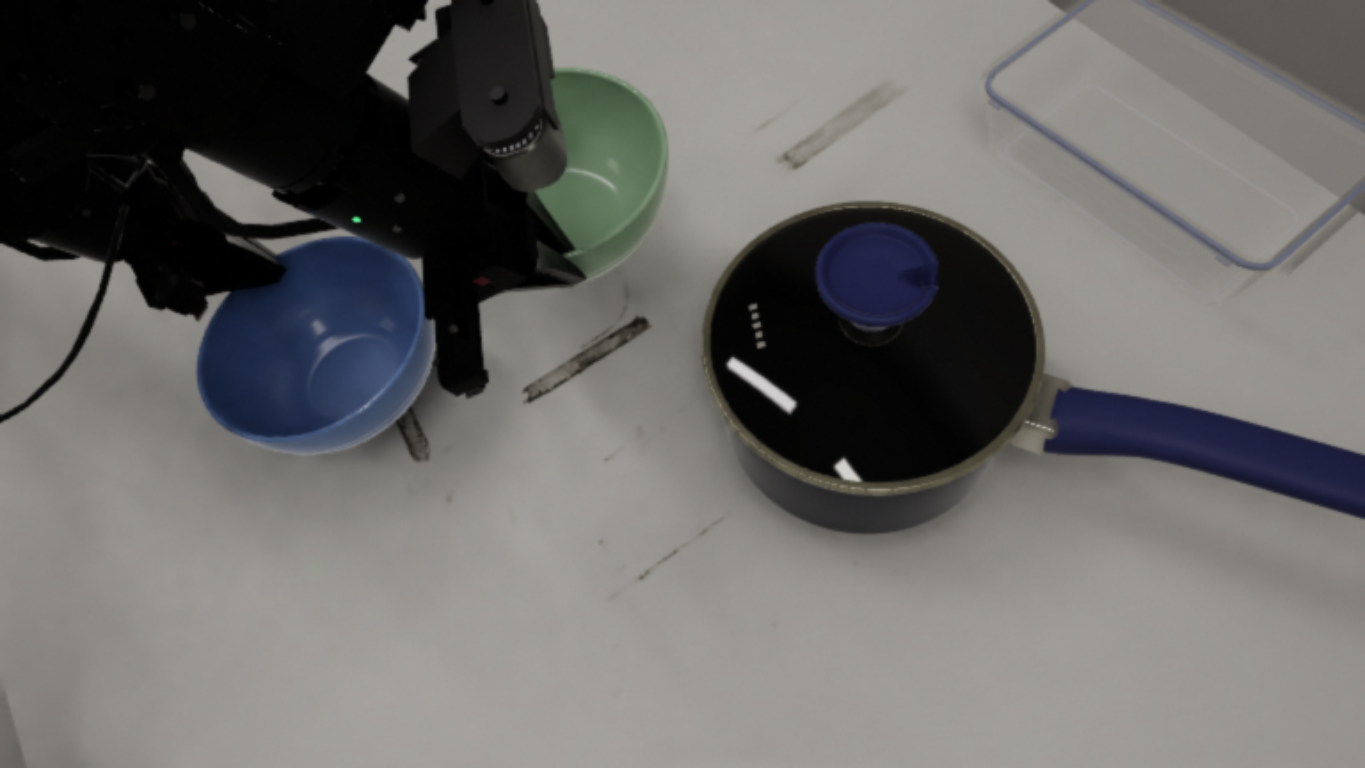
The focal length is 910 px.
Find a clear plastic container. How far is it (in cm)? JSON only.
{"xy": [1257, 136], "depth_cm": 51.3}
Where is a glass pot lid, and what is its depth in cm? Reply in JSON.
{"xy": [834, 370], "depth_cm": 43.2}
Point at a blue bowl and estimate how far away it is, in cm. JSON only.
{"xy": [363, 310], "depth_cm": 56.5}
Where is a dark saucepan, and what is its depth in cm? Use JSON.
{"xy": [1243, 448], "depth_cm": 39.3}
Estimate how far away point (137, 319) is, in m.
0.623
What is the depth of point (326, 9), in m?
0.281
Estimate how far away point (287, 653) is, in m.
0.500
